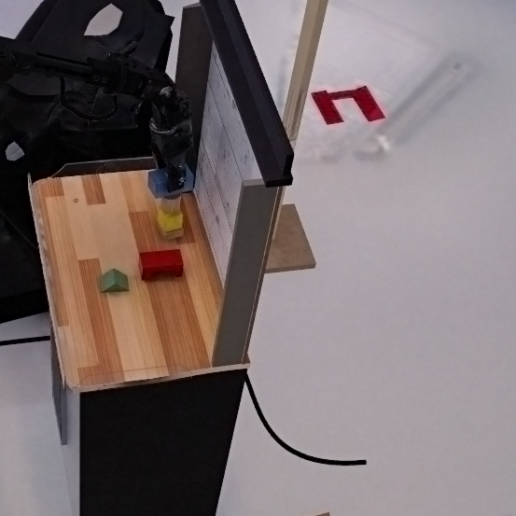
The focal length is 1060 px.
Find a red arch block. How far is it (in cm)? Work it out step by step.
Pixel: (150, 267)
Edge pixels: (138, 266), (182, 262)
Apparent size = sqrt((182 - 138)**2 + (266 - 262)**2) = 44 px
Actual size ~ 6.5 cm
Distance from the camera = focal length * actual size / apparent size = 1060 * 6.5 / 44 = 156.6 cm
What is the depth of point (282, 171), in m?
1.174
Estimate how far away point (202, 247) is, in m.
1.585
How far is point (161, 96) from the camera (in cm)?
137.1
